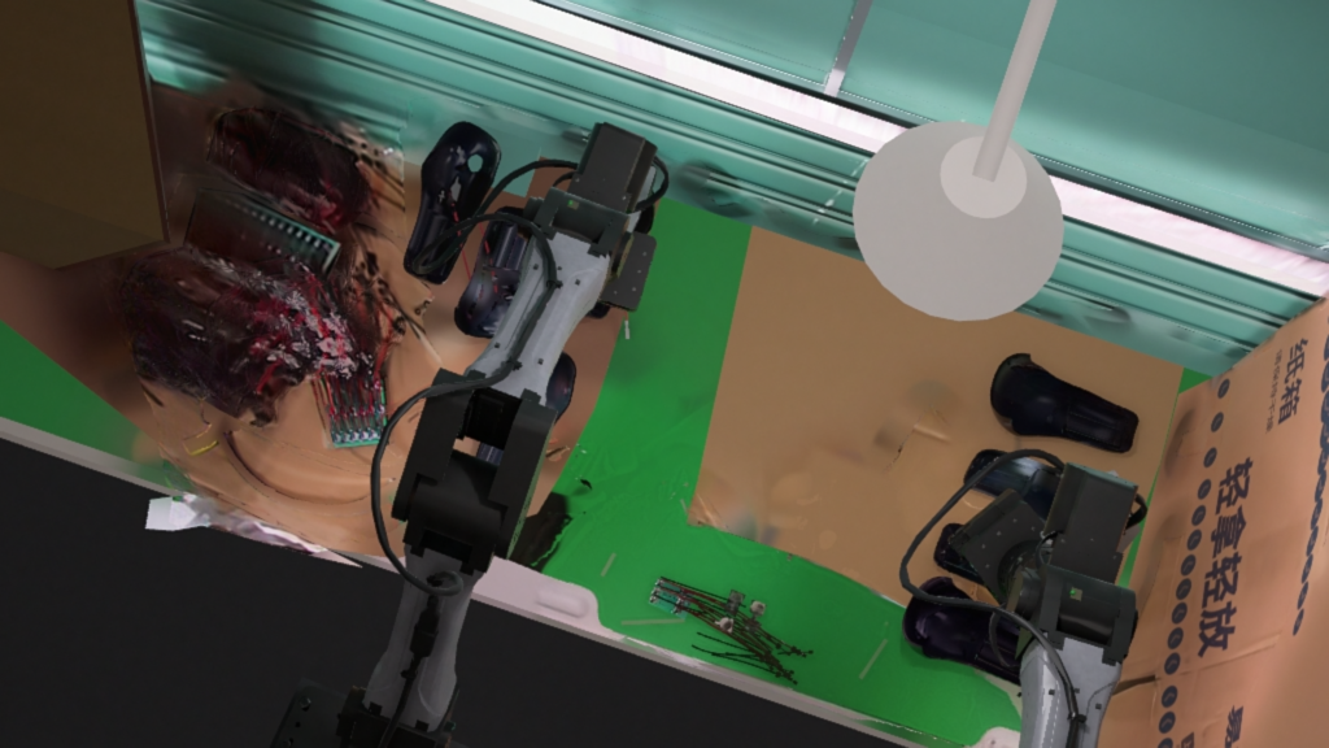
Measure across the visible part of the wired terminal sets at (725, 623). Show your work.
Actual size ≈ 15.2 cm
Opposite edges: (650, 597), (812, 654)
Apparent size = √((812 − 650)² + (654 − 597)²) = 172 px
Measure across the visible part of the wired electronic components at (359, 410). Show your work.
Actual size ≈ 6.6 cm
Opposite edges: (351, 377), (368, 446)
Apparent size = √((368 − 351)² + (446 − 377)²) = 71 px
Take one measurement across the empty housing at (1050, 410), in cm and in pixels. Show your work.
Actual size ≈ 13.9 cm
Opposite edges: (993, 378), (1126, 453)
Apparent size = √((1126 − 993)² + (453 − 378)²) = 153 px
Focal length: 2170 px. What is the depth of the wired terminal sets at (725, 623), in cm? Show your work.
Distance from the camera = focal length × actual size ÷ apparent size = 2170 × 15.2 ÷ 172 = 191.8 cm
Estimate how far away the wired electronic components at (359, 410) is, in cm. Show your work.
Distance from the camera = focal length × actual size ÷ apparent size = 2170 × 6.6 ÷ 71 = 201.7 cm
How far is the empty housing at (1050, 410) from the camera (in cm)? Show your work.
Distance from the camera = focal length × actual size ÷ apparent size = 2170 × 13.9 ÷ 153 = 197.1 cm
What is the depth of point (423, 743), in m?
1.717
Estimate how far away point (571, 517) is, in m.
1.942
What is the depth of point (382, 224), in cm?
200.8
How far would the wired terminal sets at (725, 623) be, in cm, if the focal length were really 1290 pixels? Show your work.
Distance from the camera = focal length × actual size ÷ apparent size = 1290 × 15.2 ÷ 172 = 114.0 cm
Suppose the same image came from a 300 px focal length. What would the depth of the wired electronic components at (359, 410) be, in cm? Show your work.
Distance from the camera = focal length × actual size ÷ apparent size = 300 × 6.6 ÷ 71 = 27.9 cm
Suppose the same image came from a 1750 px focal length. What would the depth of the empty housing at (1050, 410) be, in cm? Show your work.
Distance from the camera = focal length × actual size ÷ apparent size = 1750 × 13.9 ÷ 153 = 159.0 cm
